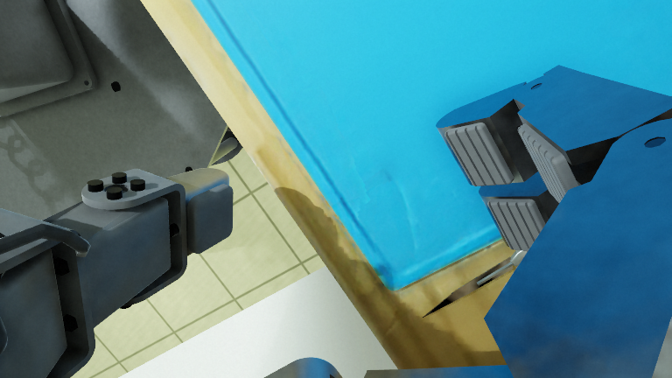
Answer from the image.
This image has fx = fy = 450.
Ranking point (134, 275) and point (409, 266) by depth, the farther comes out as point (409, 266).
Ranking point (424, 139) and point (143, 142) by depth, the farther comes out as point (143, 142).
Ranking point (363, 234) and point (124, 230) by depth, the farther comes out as point (363, 234).
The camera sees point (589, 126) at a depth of 9 centimeters.
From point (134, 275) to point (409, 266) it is 11 centimeters.
